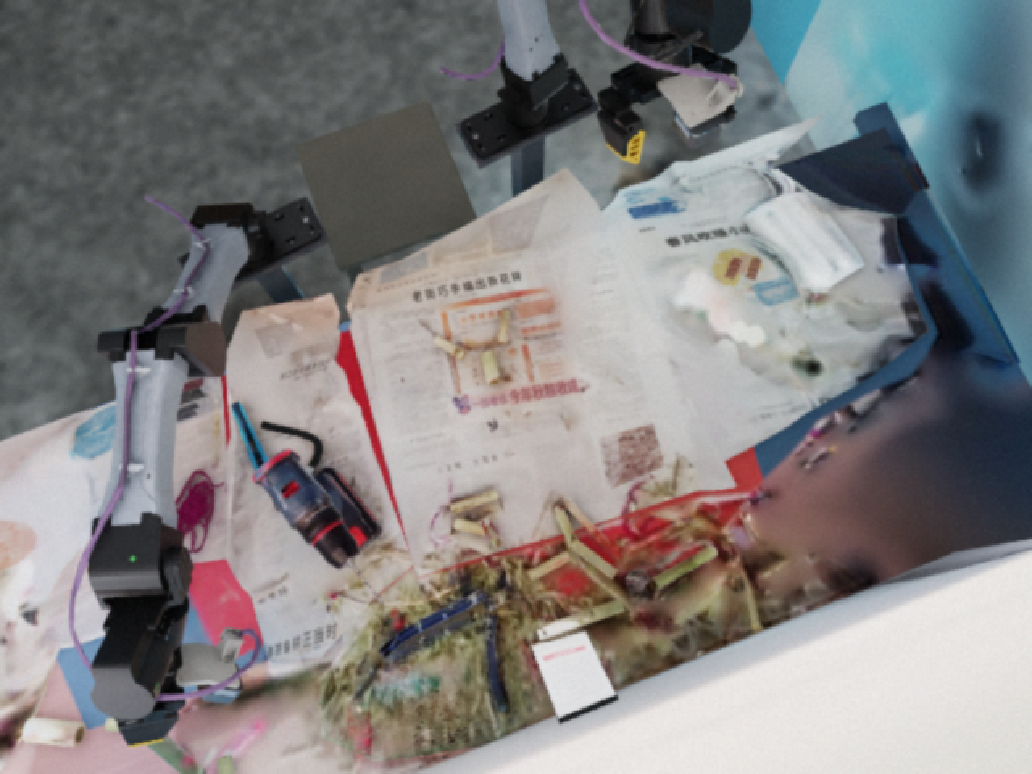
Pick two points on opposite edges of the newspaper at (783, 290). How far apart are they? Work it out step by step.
Physical size ~ 41.8 cm
Opposite edges: (715, 153), (836, 396)
Size in the image = sqrt((836 - 715)**2 + (396 - 153)**2) = 271 px
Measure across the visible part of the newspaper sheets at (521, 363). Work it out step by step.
Physical size ~ 41.9 cm
Opposite edges: (371, 406), (652, 327)
Size in the image = sqrt((652 - 371)**2 + (406 - 327)**2) = 292 px
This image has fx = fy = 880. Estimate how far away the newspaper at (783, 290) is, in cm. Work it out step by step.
Distance from the camera = focal length * physical size / size in the image = 880 * 41.8 / 271 = 135.7 cm
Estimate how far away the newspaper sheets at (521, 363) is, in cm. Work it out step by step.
Distance from the camera = focal length * physical size / size in the image = 880 * 41.9 / 292 = 126.3 cm
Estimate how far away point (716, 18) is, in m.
0.804
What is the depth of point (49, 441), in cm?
123.4
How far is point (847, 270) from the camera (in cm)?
126.8
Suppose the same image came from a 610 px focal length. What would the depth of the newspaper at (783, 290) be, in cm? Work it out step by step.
Distance from the camera = focal length * physical size / size in the image = 610 * 41.8 / 271 = 94.1 cm
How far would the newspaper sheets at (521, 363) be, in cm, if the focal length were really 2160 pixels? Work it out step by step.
Distance from the camera = focal length * physical size / size in the image = 2160 * 41.9 / 292 = 309.9 cm
